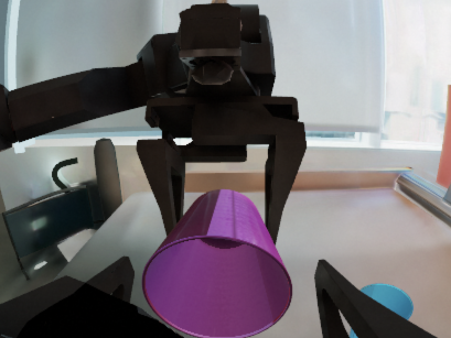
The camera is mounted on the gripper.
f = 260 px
how far left right up down to get on the spot at 441,320
Answer in m. Round it. right by 0.32, down by 0.24
By how much should the gripper move forward to bring its tips level with the purple plastic cup at 193,266 in m? Round it. 0.03
How far should the fingers shift up or down, in the wrist frame, to be in line with the spot at 153,100 in m? Round it. up by 0.07
Relative to the hand, does the purple plastic cup at 193,266 fall on the left or right? left
Still short of the spot at 441,320 after the jaws advance 0.02 metres straight ahead? yes
Based on this wrist cam shot, is the spot at 153,100 left of where the TCP is now? yes
The spot at 153,100: still ahead of the fingertips after they advance 0.04 metres in the direction they face? yes
